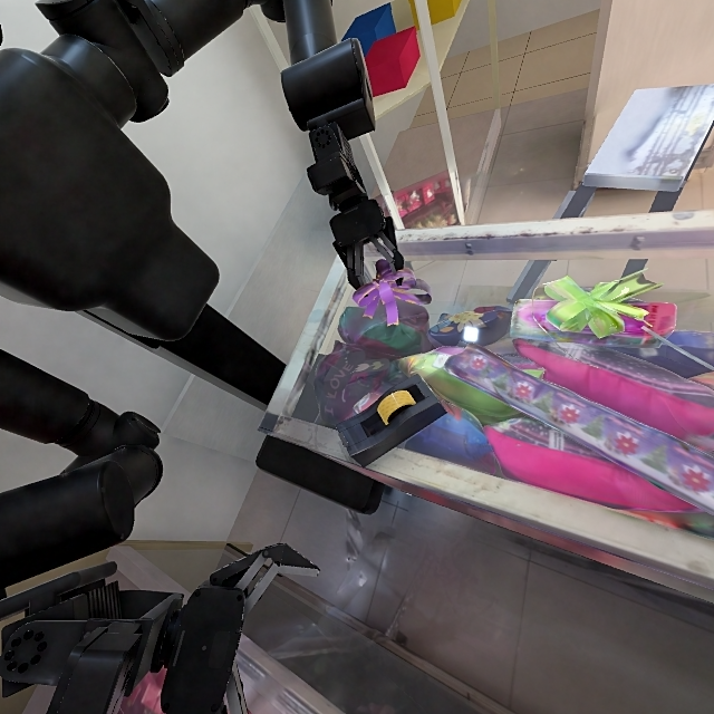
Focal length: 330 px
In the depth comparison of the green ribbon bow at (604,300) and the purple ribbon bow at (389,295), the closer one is the green ribbon bow.
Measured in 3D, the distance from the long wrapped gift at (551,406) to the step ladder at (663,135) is seventy centimetres.
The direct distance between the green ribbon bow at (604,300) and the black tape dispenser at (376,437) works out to thirty-two centimetres.
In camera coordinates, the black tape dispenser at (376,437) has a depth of forty-four centimetres.
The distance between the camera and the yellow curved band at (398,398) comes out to forty-three centimetres.
